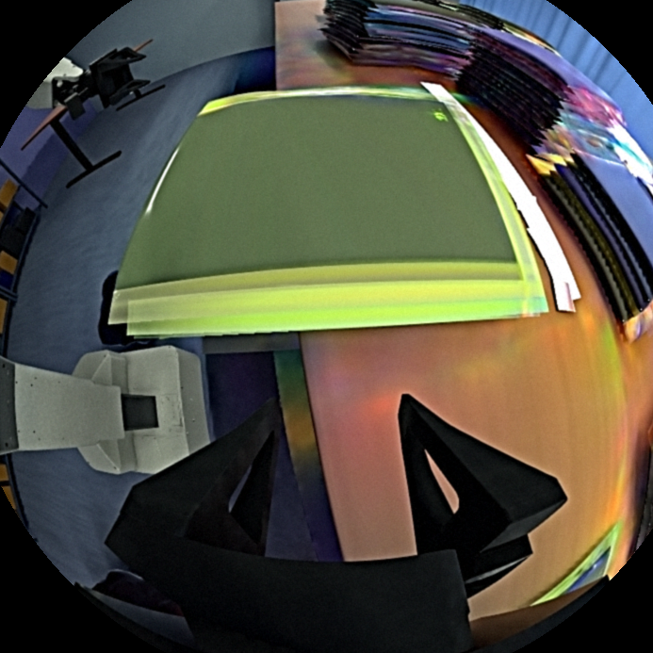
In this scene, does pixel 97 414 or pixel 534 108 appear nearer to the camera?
pixel 534 108

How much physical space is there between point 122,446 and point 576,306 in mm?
1274

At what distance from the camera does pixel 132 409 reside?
2.225 feet

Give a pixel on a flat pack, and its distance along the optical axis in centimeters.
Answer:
(351, 238), 16.2 centimeters

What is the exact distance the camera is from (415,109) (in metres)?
0.215

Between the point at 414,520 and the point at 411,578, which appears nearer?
the point at 411,578

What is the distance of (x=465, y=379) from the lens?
0.637ft

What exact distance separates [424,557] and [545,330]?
0.892 ft

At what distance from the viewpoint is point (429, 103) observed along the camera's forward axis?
223mm

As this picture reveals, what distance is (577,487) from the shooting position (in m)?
0.153

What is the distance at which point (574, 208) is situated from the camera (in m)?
0.225

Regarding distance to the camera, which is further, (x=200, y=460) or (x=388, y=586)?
(x=200, y=460)

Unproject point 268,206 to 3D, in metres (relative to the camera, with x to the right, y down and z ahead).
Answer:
(-0.043, -0.086, 0.172)

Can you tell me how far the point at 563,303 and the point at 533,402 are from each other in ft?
0.399

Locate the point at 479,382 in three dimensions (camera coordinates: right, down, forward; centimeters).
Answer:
(13.0, 4.9, 19.3)

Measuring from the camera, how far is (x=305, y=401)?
45.5cm

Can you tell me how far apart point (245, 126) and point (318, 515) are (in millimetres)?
594

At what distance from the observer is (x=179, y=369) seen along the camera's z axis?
2.825 feet
